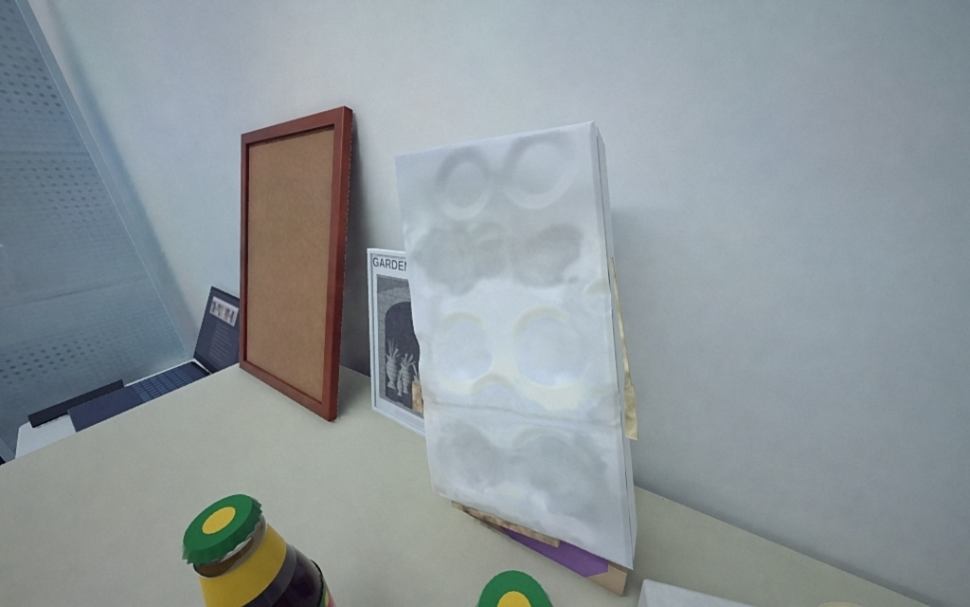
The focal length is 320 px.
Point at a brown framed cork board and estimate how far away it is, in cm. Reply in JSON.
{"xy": [305, 295], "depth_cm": 47.2}
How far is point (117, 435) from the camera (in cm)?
45.4
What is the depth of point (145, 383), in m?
0.853
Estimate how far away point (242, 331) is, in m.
0.582
